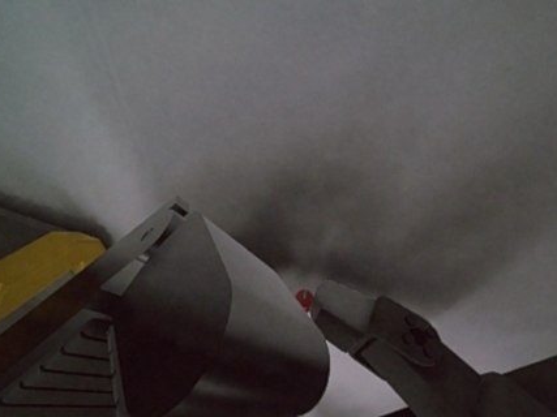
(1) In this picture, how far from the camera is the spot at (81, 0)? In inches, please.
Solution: Approx. 2.7 inches.
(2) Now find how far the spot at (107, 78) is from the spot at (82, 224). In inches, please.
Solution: Approx. 5.0 inches.
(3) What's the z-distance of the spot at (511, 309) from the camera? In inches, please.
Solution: Approx. 3.1 inches.
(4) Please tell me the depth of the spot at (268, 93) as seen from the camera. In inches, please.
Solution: Approx. 2.5 inches.
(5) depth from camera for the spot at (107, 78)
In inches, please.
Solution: Approx. 3.2 inches.
